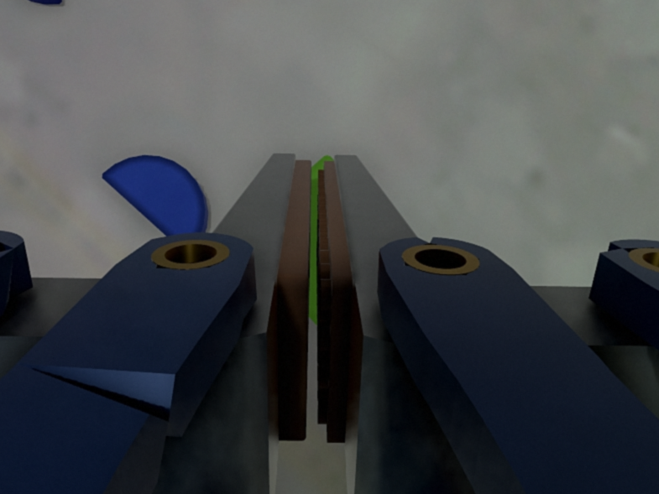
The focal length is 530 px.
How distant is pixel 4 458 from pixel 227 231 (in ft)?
0.13

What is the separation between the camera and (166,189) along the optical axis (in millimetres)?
109

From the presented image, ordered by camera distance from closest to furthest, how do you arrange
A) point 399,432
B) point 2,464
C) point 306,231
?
point 2,464 → point 399,432 → point 306,231

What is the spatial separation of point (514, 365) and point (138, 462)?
0.063ft

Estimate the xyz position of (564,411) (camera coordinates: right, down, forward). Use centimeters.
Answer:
(1.1, 0.8, 2.5)

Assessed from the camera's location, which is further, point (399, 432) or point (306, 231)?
point (306, 231)

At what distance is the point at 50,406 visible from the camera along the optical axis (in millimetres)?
24

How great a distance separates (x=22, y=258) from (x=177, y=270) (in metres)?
0.01

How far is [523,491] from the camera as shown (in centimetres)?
2.1

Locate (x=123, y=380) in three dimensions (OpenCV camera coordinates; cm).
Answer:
(-1.0, 0.7, 2.7)

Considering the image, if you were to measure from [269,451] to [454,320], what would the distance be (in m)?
0.02

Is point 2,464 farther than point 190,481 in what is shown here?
No

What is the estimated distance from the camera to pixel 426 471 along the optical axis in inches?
1.71

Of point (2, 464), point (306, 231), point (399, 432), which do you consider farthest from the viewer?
point (306, 231)

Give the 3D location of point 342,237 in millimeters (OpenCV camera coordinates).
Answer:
(1, -1, 61)

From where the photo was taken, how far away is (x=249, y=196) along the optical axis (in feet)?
0.24

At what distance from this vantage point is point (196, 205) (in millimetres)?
109

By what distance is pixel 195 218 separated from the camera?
0.355ft

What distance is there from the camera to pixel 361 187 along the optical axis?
7.9 cm

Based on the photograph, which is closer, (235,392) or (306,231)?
(235,392)

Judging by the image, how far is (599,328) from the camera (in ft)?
0.14
